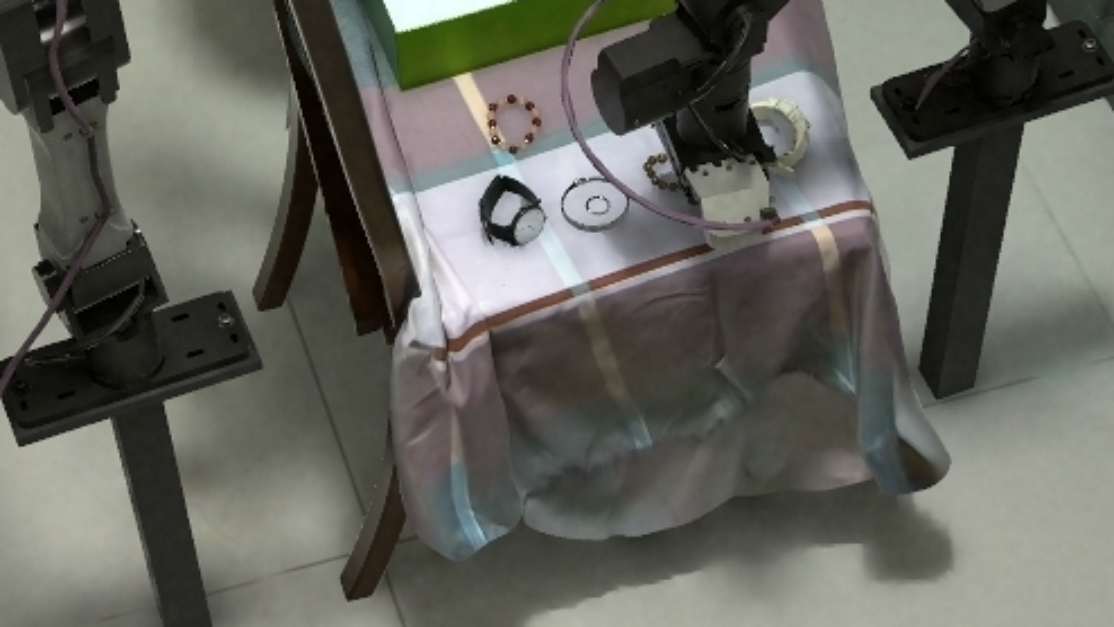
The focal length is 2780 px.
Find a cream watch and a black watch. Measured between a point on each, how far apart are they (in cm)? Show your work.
Cream watch: at (776, 111), depth ≈ 239.4 cm
Black watch: at (517, 233), depth ≈ 234.1 cm
Offset across the image ≈ 24.9 cm
Depth offset = 239.4 - 234.1 = 5.3 cm
Total distance = √(offset across the image² + depth offset²) = √(24.9² + 5.3²) = 25.5 cm
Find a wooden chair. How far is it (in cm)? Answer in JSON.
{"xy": [355, 192], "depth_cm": 215.3}
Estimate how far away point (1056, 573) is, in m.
2.685
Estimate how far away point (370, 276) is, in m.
2.352
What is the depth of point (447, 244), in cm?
235.9
